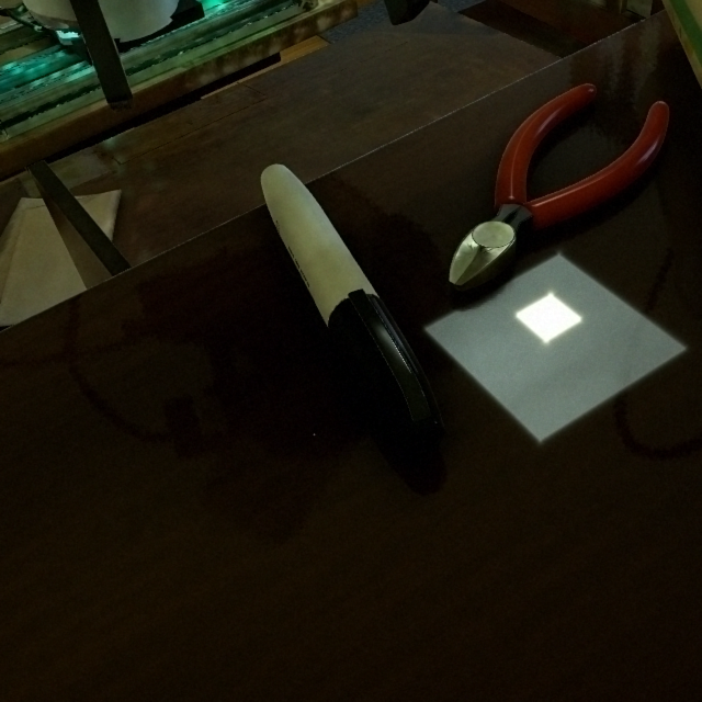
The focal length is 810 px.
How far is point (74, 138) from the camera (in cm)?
102.2
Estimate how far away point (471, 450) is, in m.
0.220
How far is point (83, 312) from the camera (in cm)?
27.7
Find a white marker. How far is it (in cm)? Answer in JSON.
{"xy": [329, 267], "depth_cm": 25.0}
